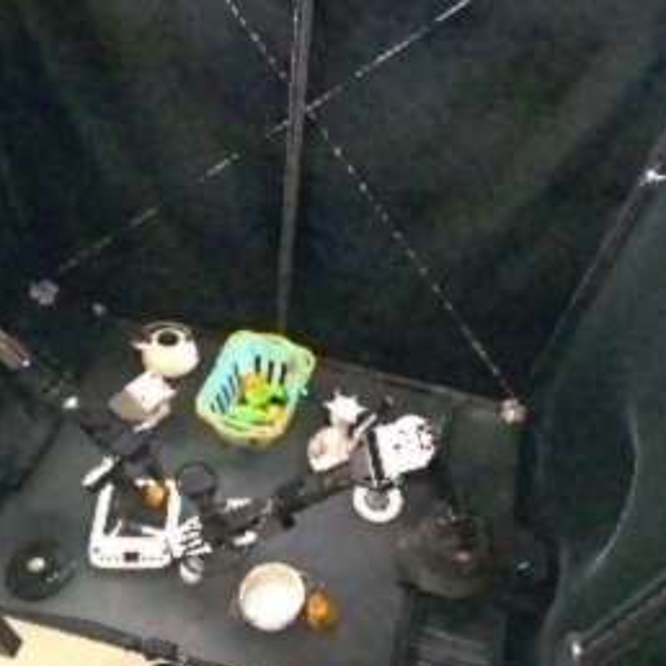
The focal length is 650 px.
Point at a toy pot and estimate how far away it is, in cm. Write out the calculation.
Location: (274, 589)
Edge pixels: (255, 627), (286, 565)
Span in the image = √((286 − 255)² + (627 − 565)²) = 69 px
True span ≈ 12.3 cm
Distance from the camera = focal length × true span ÷ span in the image = 650 × 12.3 ÷ 69 = 115.9 cm
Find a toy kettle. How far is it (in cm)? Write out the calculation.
Location: (176, 360)
Edge pixels: (150, 323), (185, 375)
Span in the image = √((185 − 150)² + (375 − 323)²) = 63 px
True span ≈ 14.0 cm
Distance from the camera = focal length × true span ÷ span in the image = 650 × 14.0 ÷ 63 = 144.4 cm
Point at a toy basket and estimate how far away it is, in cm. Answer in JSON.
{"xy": [238, 434], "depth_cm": 130.6}
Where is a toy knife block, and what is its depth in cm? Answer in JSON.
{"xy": [145, 391], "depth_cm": 134.1}
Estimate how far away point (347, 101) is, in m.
1.107
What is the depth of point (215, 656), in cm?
116.8
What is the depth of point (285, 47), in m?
1.057
